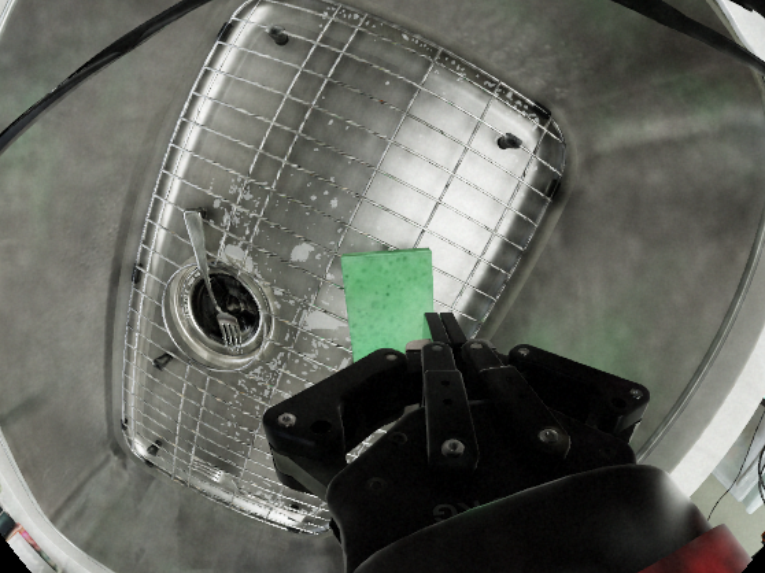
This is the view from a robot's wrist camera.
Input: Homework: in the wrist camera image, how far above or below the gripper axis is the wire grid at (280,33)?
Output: Jog 0.216 m up.
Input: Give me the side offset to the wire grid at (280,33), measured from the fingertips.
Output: Something like 0.119 m to the left.
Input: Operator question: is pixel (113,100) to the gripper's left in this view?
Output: Yes.
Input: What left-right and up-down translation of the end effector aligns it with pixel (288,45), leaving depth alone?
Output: The move is 0.118 m to the left and 0.214 m up.
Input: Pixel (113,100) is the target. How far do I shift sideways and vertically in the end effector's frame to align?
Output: To line the gripper up with pixel (113,100) in its own frame, it should move 0.233 m to the left and 0.153 m up.
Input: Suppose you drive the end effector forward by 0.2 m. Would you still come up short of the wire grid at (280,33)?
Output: No.
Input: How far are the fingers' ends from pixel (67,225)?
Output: Looks like 0.288 m.
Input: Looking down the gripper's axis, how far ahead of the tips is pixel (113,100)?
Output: I'd say 0.037 m.
